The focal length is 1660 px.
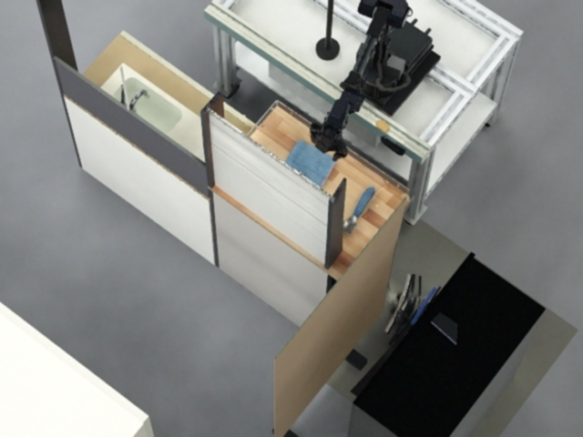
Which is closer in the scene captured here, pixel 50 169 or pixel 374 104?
pixel 374 104

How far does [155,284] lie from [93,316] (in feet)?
0.579

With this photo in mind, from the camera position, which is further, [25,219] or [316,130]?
[25,219]

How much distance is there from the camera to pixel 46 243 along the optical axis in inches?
168.11

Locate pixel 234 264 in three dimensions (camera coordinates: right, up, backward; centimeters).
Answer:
(-14.2, -11.4, -413.2)

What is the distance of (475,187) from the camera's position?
4.343 meters

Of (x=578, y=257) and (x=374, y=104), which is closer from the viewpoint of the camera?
(x=374, y=104)

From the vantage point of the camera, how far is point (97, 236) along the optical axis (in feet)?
14.039

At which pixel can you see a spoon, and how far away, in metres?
[367,196], 3.754 metres

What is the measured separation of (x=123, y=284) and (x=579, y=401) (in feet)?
3.883

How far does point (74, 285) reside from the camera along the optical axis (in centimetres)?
422.8

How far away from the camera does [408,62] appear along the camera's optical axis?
382.6 centimetres

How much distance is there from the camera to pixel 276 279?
157.38 inches

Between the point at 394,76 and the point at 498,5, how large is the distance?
89.0cm

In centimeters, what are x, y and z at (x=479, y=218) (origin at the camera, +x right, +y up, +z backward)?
(48.8, -0.1, -430.9)

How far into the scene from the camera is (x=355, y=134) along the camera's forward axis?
4193 mm

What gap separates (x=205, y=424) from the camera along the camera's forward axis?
4.094m

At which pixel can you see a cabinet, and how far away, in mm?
[127, 37], 4006 mm

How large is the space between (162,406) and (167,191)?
53.9cm
